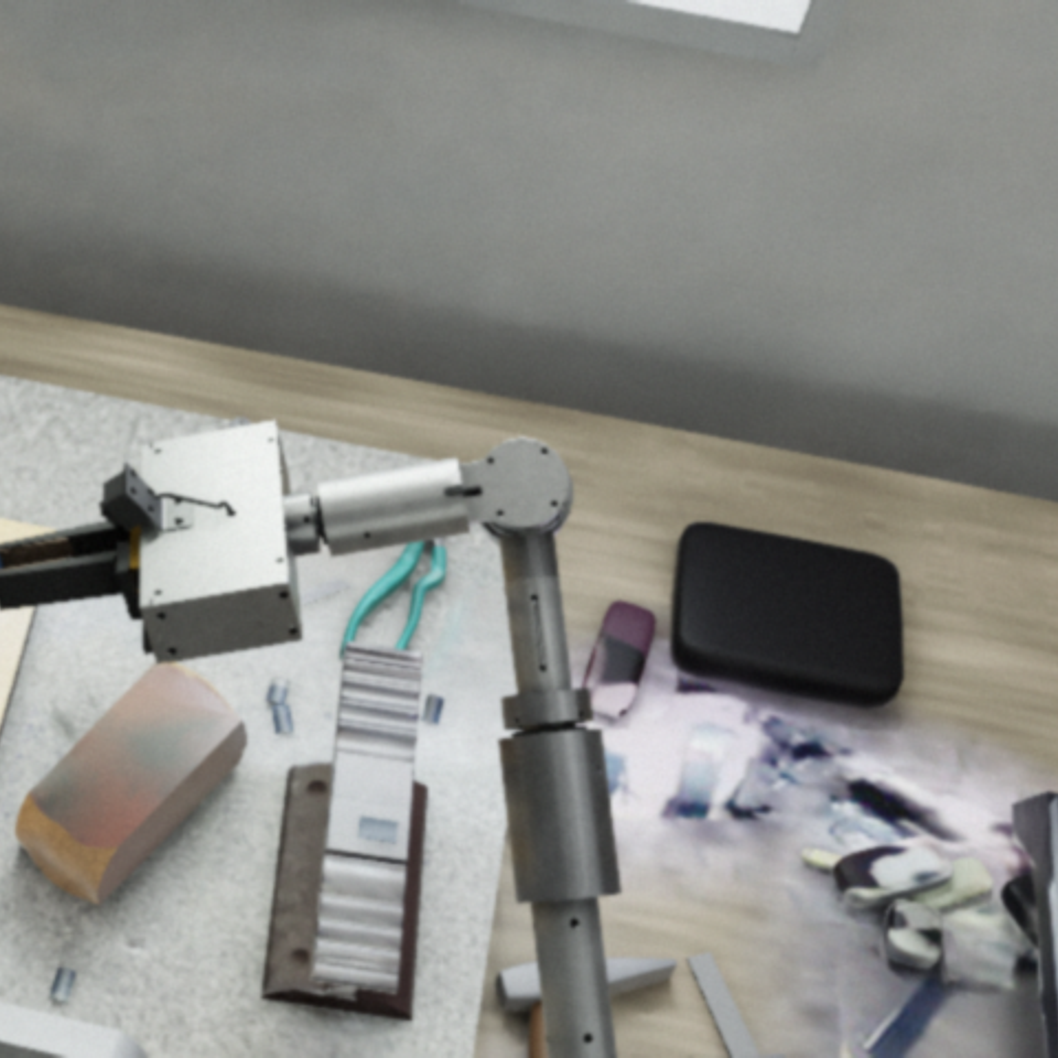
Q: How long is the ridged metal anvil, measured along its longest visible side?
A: 0.25 m
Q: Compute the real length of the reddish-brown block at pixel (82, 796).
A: 0.17 m
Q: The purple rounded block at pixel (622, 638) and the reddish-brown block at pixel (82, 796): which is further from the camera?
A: The purple rounded block
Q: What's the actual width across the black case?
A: 0.18 m
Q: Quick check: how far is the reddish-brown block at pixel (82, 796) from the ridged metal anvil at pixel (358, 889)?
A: 0.20 m
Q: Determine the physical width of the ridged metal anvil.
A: 0.10 m
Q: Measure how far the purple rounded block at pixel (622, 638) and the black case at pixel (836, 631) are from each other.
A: 0.17 m
